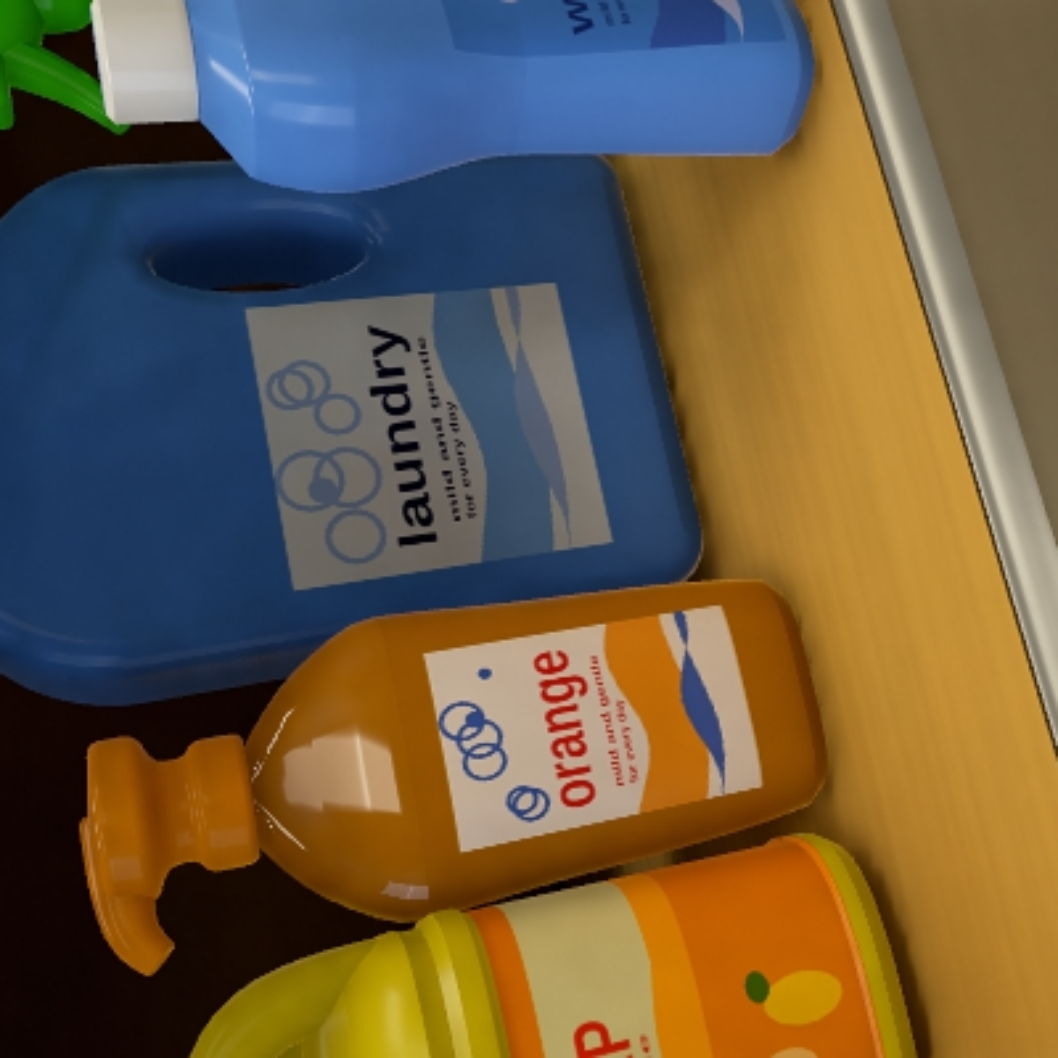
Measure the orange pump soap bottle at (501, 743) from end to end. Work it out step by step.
Physical span ≈ 16.5 cm
Opposite edges: (254, 802), (808, 671)
Span in pixels = √((808 - 254)² + (802 - 671)²) = 569 px
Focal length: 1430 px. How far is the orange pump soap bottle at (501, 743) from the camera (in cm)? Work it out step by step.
Distance from the camera = focal length · physical span / span in pixels = 1430 · 16.5 / 569 = 41.5 cm
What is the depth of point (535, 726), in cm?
40.7
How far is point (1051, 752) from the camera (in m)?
0.330
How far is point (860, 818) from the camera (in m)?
0.427
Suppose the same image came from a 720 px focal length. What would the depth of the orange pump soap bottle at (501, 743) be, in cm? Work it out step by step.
Distance from the camera = focal length · physical span / span in pixels = 720 · 16.5 / 569 = 20.9 cm
